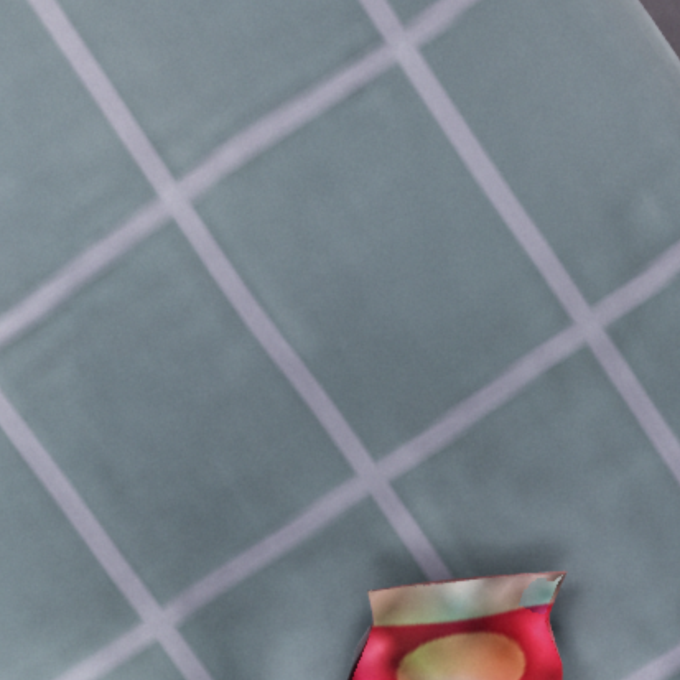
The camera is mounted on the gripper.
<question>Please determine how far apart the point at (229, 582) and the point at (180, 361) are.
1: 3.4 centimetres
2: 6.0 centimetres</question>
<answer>1</answer>
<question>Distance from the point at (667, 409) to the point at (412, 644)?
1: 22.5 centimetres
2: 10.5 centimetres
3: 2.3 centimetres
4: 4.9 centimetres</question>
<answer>4</answer>
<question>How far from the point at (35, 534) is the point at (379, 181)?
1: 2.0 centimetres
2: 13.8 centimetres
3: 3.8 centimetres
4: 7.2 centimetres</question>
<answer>4</answer>
